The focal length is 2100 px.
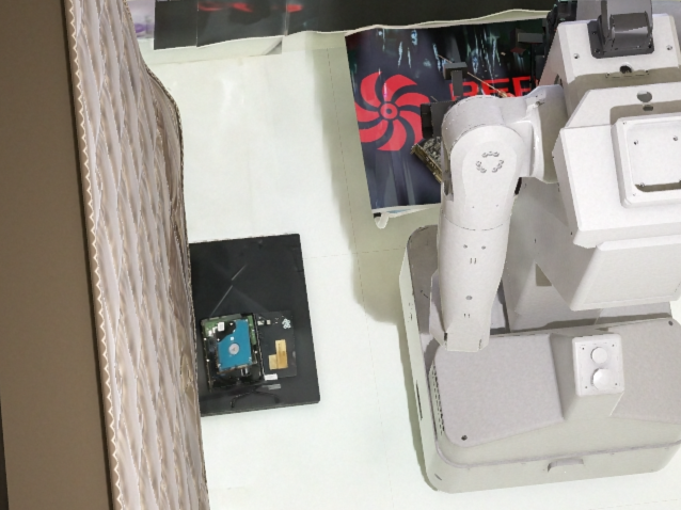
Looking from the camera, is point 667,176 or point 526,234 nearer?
point 667,176

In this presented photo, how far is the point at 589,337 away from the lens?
364.5cm

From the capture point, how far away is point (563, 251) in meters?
3.405

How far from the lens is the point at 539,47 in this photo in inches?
168.73

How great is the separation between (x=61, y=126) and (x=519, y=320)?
117.6cm

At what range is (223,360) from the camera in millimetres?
4227

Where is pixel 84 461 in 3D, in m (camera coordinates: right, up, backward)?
(-0.354, -0.286, -2.913)

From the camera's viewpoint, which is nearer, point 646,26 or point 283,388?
point 646,26

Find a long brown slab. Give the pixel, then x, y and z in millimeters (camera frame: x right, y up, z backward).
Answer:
(85, 228), at (-367, 38, -3034)

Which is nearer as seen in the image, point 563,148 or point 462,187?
point 563,148

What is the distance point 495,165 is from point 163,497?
0.754 metres

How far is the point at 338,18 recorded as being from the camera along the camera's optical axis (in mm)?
4415

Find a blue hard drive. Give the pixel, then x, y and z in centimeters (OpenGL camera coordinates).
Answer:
(238, 349), at (-20.5, -19.0, -423.7)

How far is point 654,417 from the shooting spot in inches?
151.86

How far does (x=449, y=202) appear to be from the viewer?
336.2cm

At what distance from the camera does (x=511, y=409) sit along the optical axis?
3.840m

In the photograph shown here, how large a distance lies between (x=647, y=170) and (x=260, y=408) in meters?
1.362

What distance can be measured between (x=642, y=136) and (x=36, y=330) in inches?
36.63

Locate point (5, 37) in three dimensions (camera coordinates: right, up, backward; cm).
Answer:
(-50.1, 32.5, -315.1)
